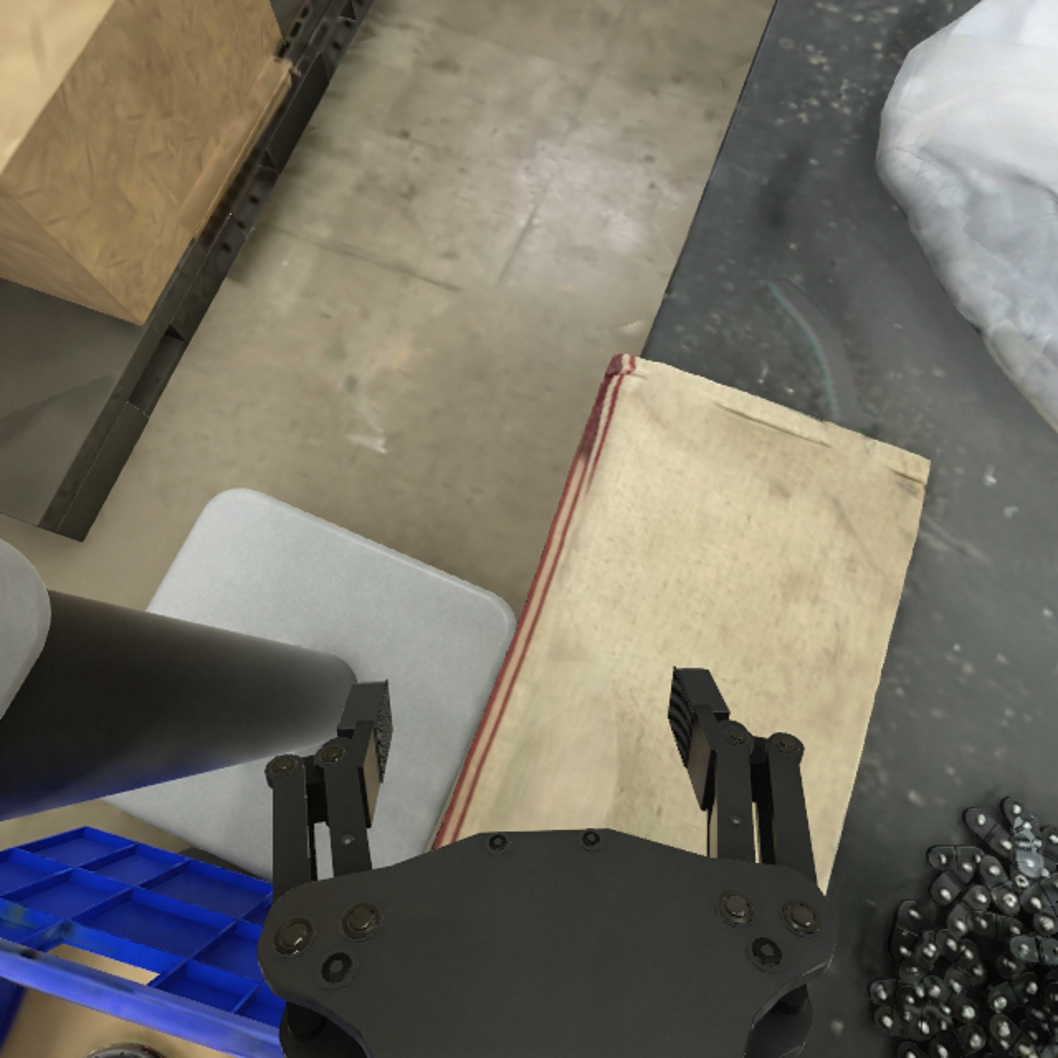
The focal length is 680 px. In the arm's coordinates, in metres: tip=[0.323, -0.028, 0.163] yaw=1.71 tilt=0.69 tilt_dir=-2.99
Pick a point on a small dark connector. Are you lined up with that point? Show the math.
Small dark connector: pixel (1020, 946)
Going straight down, the gripper lands at: (526, 694)
Error right in the image ≈ 0.187 m
Error up in the image ≈ -0.103 m
Image right, in the arm's axes = (cos(yaw), sin(yaw)) = (cos(1.71), sin(1.71)) = (-0.139, 0.990)
Image up, in the arm's axes = (-sin(yaw), cos(yaw)) = (-0.990, -0.139)
Move = error right · image right + error up · image up = 0.187 · (-0.139, 0.990) + (-0.103) · (-0.990, -0.139) = (0.076, 0.199) m
Goal = tip + move = (0.323, -0.028) + (0.076, 0.199) = (0.399, 0.171) m
Distance to move = √(0.076² + 0.199²) = 0.213 m
Lined up (within 0.02 m)? 0.213 ≥ 0.02, so no
